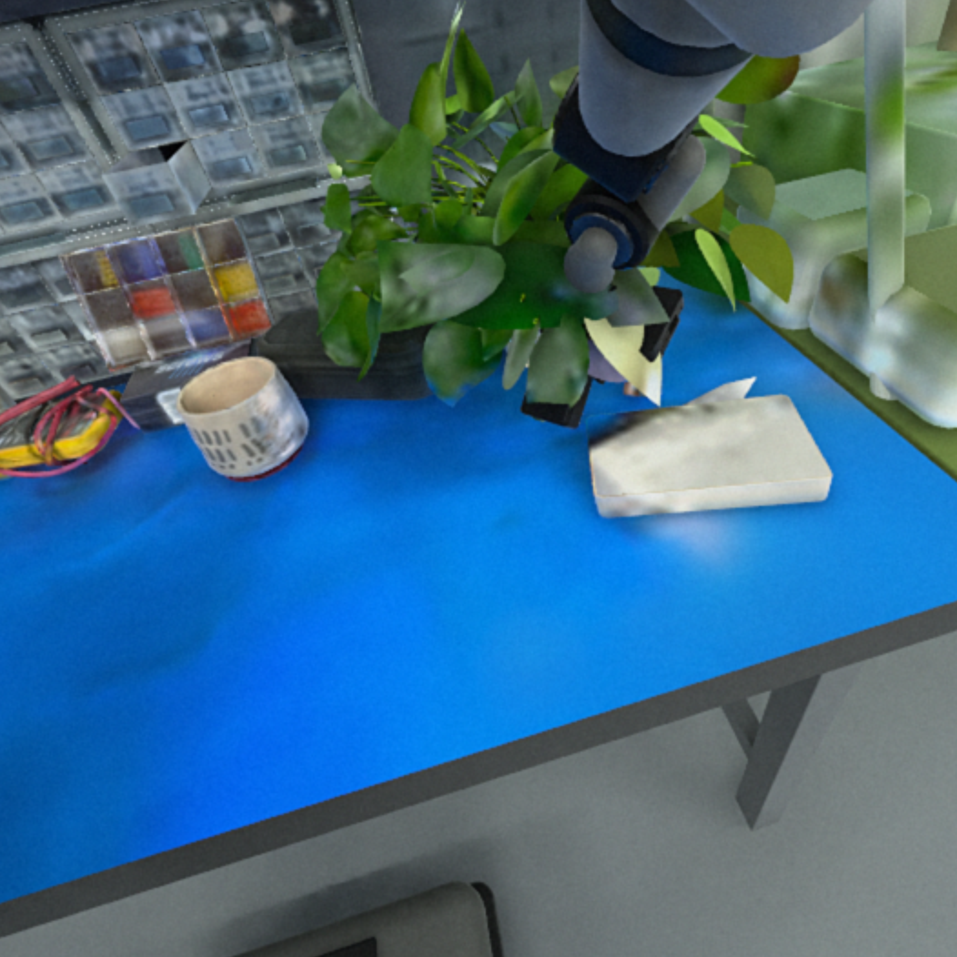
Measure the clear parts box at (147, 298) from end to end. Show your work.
Actual size ≈ 19.6 cm
Opposite edges: (84, 313), (258, 272)
Size in pixels = √((258 - 84)² + (313 - 272)²) = 179 px
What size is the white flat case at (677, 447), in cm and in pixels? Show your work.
Actual size ≈ 18.1 cm
Opposite edges: (589, 454), (811, 437)
Size in pixels = √((811 - 589)² + (454 - 437)²) = 223 px
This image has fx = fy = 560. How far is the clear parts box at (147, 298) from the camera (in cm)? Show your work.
Distance = focal length · actual size / size in pixels = 560 · 19.6 / 179 = 61.3 cm
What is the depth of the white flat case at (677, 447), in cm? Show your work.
Distance = focal length · actual size / size in pixels = 560 · 18.1 / 223 = 45.5 cm
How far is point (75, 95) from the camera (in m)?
0.546
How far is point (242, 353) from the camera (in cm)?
65.2
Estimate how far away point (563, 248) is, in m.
0.383
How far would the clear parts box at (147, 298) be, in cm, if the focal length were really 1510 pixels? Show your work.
Distance = focal length · actual size / size in pixels = 1510 · 19.6 / 179 = 165.3 cm
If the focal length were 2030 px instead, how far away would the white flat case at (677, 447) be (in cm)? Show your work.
Distance = focal length · actual size / size in pixels = 2030 · 18.1 / 223 = 164.8 cm
